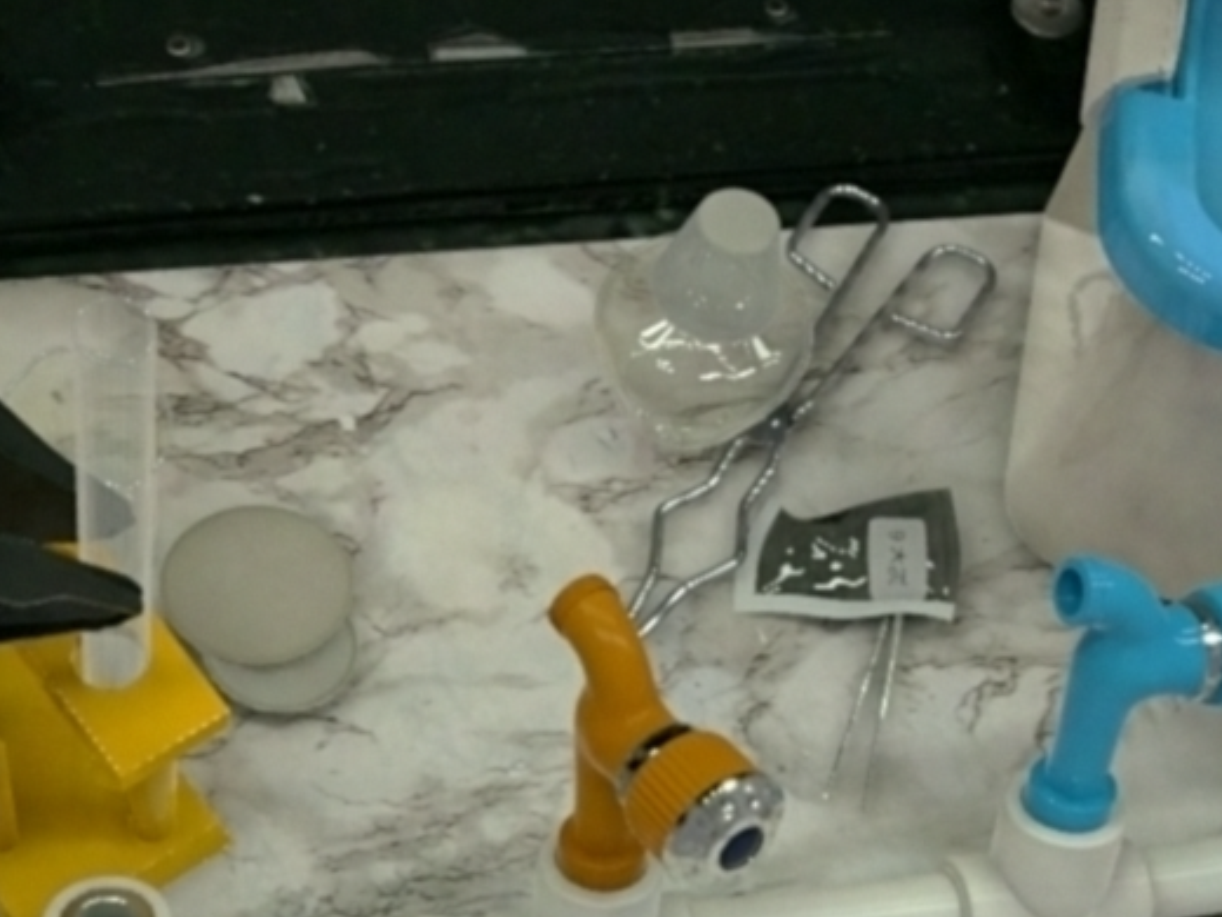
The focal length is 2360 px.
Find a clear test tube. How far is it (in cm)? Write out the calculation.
Pixel: (123, 328)
Edges: (77, 492), (152, 492)
Size in pixels = 152 − 77 = 75 px
Actual size ≈ 1.9 cm
Depth = focal length × actual size ÷ size in pixels = 2360 × 1.9 ÷ 75 = 59.8 cm
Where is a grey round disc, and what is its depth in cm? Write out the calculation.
Pixel: (257, 574)
Edges: (160, 585), (354, 585)
Size in pixels = 354 − 160 = 194 px
Actual size ≈ 6.6 cm
Depth = focal length × actual size ÷ size in pixels = 2360 × 6.6 ÷ 194 = 80.3 cm
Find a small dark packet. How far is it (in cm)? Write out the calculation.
Pixel: (804, 558)
Edges: (747, 549), (960, 553)
Size in pixels = √((960 − 747)² + (553 − 549)²) = 213 px
Actual size ≈ 7.4 cm
Depth = focal length × actual size ÷ size in pixels = 2360 × 7.4 ÷ 213 = 82.0 cm
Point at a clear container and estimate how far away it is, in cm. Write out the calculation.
Pixel: (647, 386)
Edges: (595, 314), (798, 378)
Size in pixels = √((798 − 595)² + (378 − 314)²) = 213 px
Actual size ≈ 7.4 cm
Depth = focal length × actual size ÷ size in pixels = 2360 × 7.4 ÷ 213 = 82.0 cm
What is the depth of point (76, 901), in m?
0.698
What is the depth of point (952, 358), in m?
0.885
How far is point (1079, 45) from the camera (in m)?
0.928
